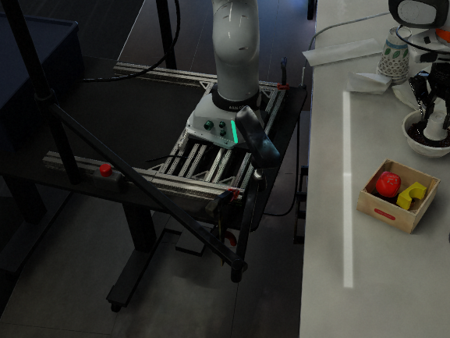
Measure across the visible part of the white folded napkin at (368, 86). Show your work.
Actual size ≈ 5.9 cm
Edges: (368, 94), (370, 73)
Size in the image = sqrt((370 - 368)^2 + (94 - 73)^2) = 21 px
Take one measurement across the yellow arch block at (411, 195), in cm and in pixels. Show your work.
Actual size ≈ 7.1 cm
Edges: (398, 205), (424, 186)
Size in the image = sqrt((424 - 398)^2 + (205 - 186)^2) = 32 px
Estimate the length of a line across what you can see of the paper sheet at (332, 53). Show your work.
Actual size ≈ 23.7 cm
Edges: (306, 58), (379, 45)
Size in the image = sqrt((379 - 306)^2 + (58 - 45)^2) = 74 px
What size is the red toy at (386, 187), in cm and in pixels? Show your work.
Actual size ≈ 5.6 cm
Edges: (383, 195), (393, 173)
Size in the image = sqrt((393 - 383)^2 + (195 - 173)^2) = 24 px
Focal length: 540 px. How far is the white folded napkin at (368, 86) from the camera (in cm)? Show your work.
Depth = focal length * actual size / size in the image = 540 * 5.9 / 21 = 151.7 cm
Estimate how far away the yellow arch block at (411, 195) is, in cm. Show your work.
Depth = focal length * actual size / size in the image = 540 * 7.1 / 32 = 119.8 cm
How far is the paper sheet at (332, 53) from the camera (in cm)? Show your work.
Depth = focal length * actual size / size in the image = 540 * 23.7 / 74 = 172.9 cm
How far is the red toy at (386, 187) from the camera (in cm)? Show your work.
Depth = focal length * actual size / size in the image = 540 * 5.6 / 24 = 126.0 cm
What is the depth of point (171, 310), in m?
2.12
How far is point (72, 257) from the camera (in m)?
2.33
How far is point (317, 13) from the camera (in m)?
1.85
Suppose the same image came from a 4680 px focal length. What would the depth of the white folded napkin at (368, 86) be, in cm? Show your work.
Depth = focal length * actual size / size in the image = 4680 * 5.9 / 21 = 1314.9 cm
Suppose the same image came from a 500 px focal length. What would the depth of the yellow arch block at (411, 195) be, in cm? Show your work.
Depth = focal length * actual size / size in the image = 500 * 7.1 / 32 = 110.9 cm
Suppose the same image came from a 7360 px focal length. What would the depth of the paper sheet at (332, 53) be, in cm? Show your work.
Depth = focal length * actual size / size in the image = 7360 * 23.7 / 74 = 2357.2 cm
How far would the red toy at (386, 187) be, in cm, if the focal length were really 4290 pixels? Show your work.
Depth = focal length * actual size / size in the image = 4290 * 5.6 / 24 = 1001.0 cm
